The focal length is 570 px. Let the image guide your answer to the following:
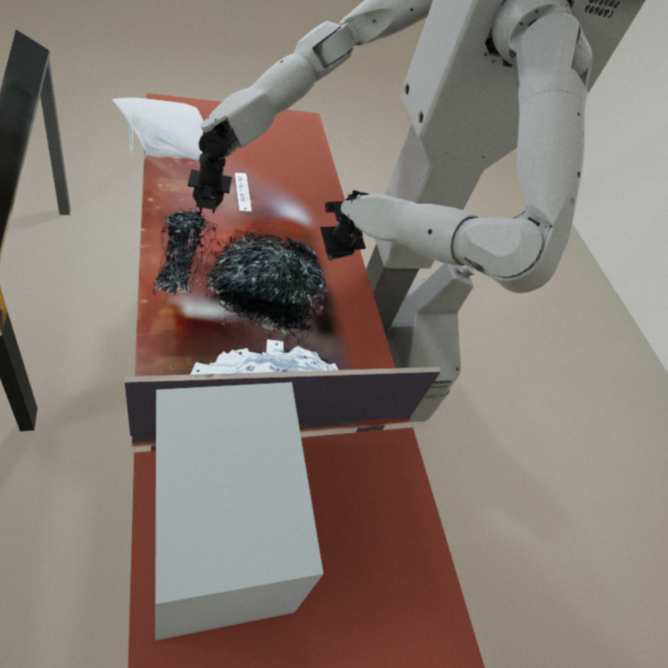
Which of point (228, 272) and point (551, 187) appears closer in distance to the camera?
point (551, 187)

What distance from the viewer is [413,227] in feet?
3.47

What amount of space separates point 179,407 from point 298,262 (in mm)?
648

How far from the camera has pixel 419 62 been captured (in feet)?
4.16

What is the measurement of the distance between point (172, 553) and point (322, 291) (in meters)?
0.81

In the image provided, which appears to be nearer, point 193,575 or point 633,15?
point 193,575

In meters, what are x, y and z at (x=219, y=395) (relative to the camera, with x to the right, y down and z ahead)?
(-0.195, 0.104, 0.993)

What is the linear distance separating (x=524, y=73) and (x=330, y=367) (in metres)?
0.76

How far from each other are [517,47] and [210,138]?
70.2 cm

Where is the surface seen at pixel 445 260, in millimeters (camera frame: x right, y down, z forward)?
(207, -136, 1033)

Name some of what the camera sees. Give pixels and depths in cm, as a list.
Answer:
- pale grey box (255, 509): 89.4 cm
- white bag (174, 128): 170.1 cm

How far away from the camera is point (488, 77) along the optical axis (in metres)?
1.18

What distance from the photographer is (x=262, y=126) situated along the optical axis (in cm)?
136.4

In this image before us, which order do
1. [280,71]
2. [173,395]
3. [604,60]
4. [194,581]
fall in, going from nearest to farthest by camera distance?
[194,581], [173,395], [604,60], [280,71]

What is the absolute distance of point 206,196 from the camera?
136.2cm

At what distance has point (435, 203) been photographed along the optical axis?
146.8 cm

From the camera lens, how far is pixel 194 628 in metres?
0.97

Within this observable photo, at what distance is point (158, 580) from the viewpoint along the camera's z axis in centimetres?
81.0
